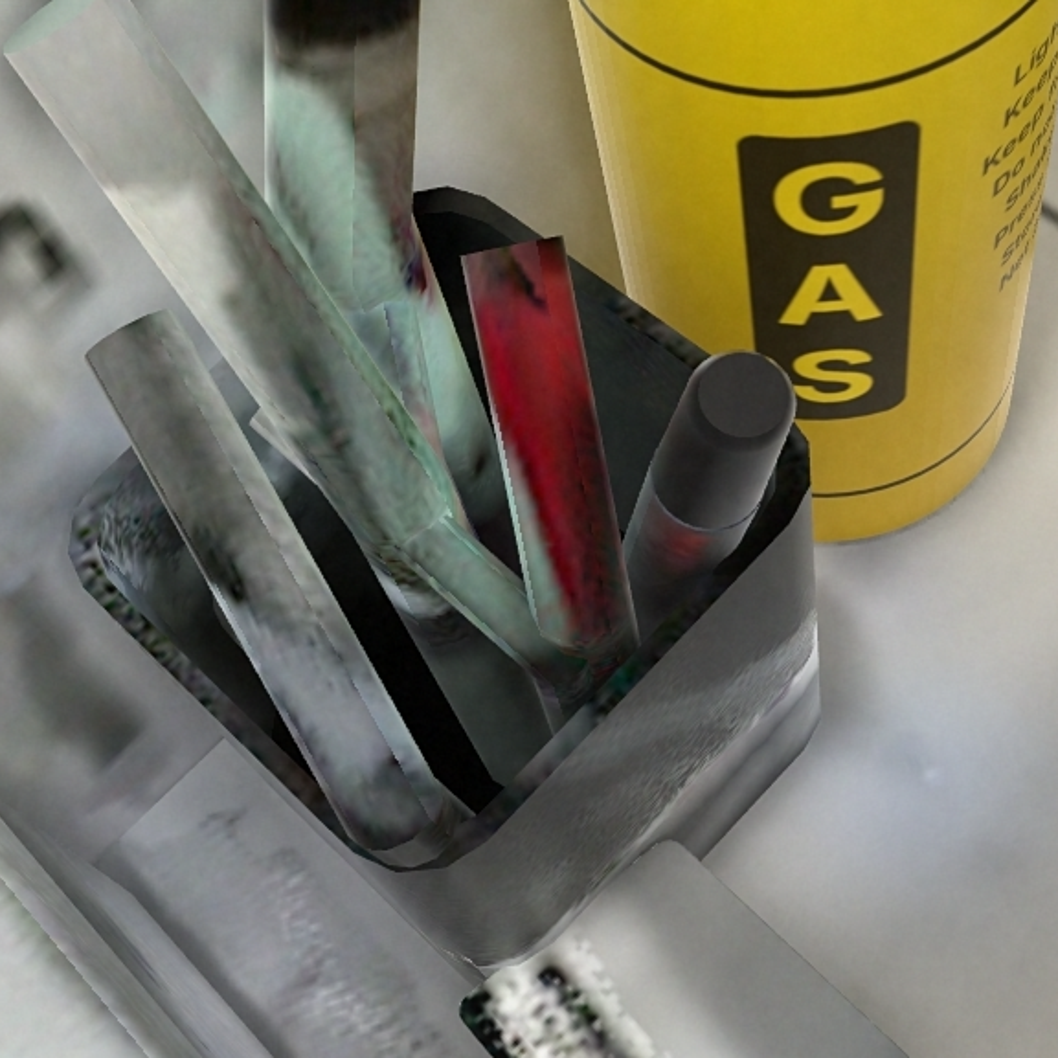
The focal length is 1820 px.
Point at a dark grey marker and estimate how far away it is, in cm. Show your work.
Pixel: (717, 449)
Edges: (672, 417), (776, 460)
Apparent size = √((776 − 672)² + (460 − 417)²) = 113 px
True size ≈ 1.2 cm
Depth = focal length × true size / apparent size = 1820 × 1.2 / 113 = 19.3 cm
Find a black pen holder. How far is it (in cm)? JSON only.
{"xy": [439, 570], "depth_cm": 22.0}
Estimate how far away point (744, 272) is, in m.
0.248
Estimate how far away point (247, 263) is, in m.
0.199
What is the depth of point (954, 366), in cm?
27.4
